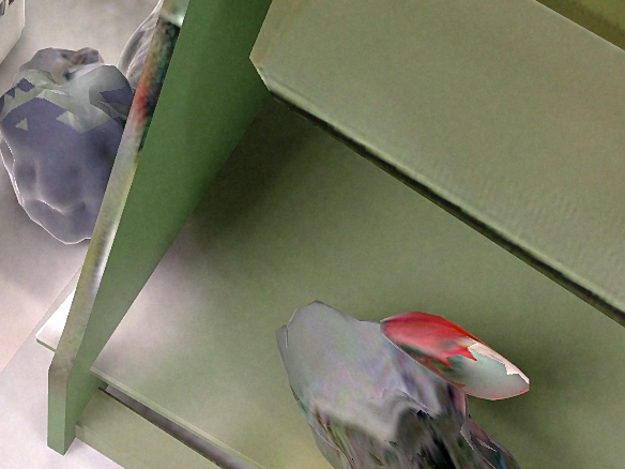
The estimated depth of the point at column 230, row 448 from the camera is 105cm.
In camera coordinates, the point at column 71, row 146 has a depth of 107cm.
In camera coordinates, the point at column 573, row 222 has a depth of 80cm.
